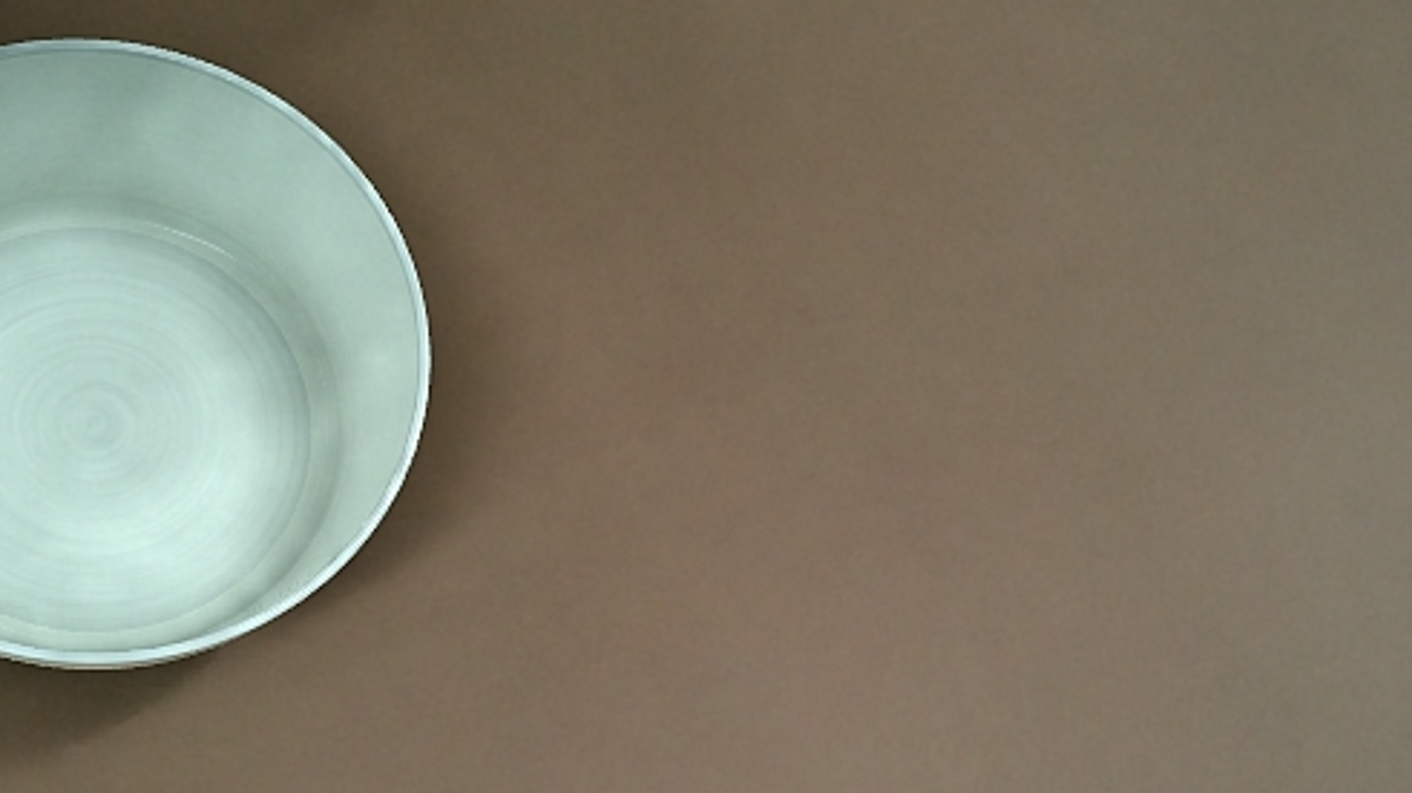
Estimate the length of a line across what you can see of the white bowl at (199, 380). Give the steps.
Physical size ≈ 11.7 cm
Edges: (86, 40), (86, 669)
Size in pixels = 669 − 40 = 629 px
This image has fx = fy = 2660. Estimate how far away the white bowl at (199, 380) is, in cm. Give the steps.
Distance from the camera = focal length × physical size / size in pixels = 2660 × 11.7 / 629 = 49.5 cm
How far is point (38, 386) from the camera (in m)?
0.516
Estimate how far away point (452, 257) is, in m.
0.549
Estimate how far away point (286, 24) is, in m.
0.554
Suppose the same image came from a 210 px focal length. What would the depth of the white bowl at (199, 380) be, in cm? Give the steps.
Distance from the camera = focal length × physical size / size in pixels = 210 × 11.7 / 629 = 3.9 cm
